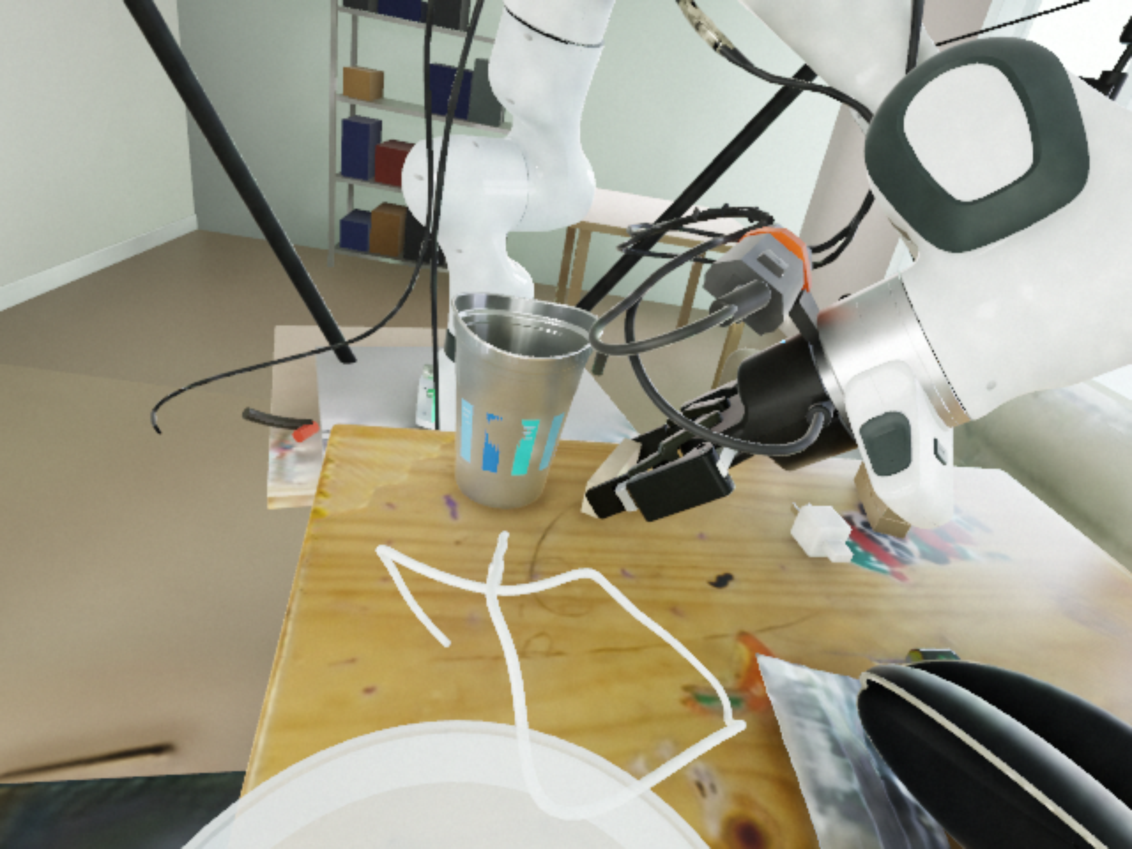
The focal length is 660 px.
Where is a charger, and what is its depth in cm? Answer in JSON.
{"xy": [823, 538], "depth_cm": 45.1}
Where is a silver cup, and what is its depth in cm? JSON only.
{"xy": [550, 349], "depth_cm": 45.6}
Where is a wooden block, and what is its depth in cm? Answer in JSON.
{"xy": [860, 481], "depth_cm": 55.1}
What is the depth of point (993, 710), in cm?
24.8
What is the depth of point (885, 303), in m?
0.34
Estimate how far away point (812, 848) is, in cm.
28.1
